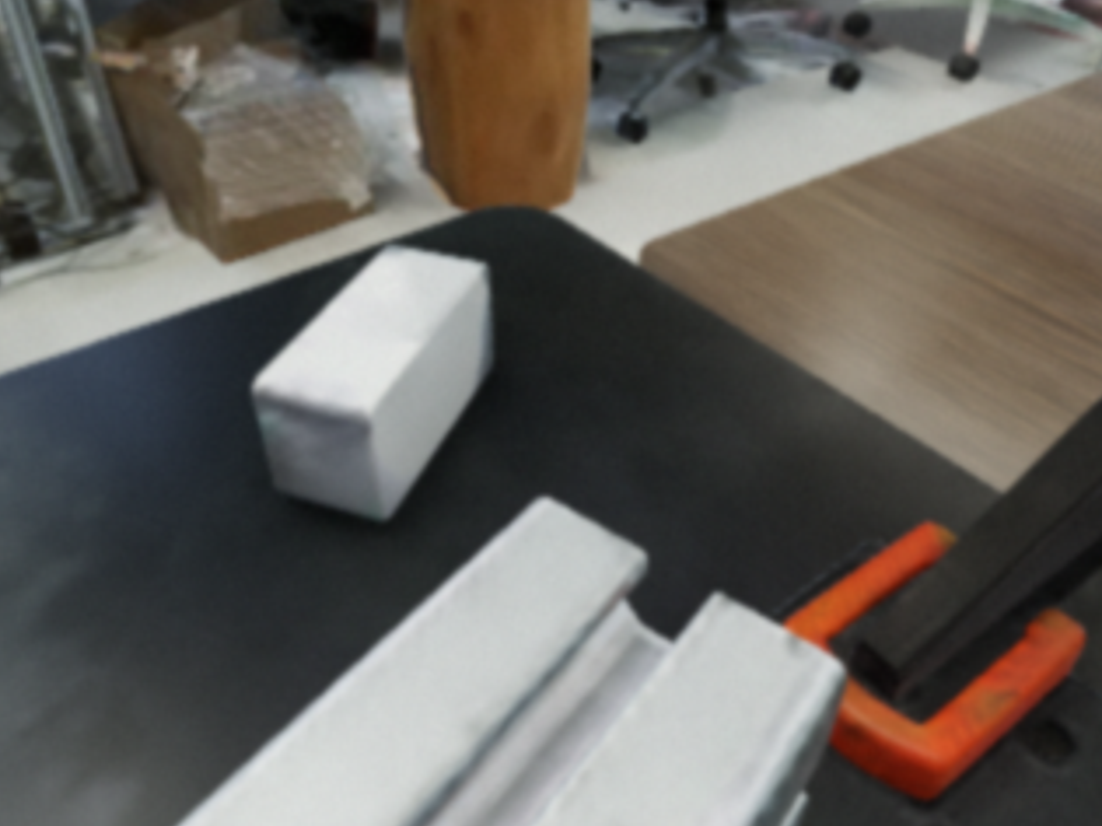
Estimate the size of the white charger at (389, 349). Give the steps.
Physical size ≈ 5.6 cm
Opposite edges: (291, 496), (451, 259)
Apparent size = √((451 - 291)² + (496 - 259)²) = 286 px
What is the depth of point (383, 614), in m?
0.162
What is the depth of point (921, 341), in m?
0.287
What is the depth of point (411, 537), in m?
0.176
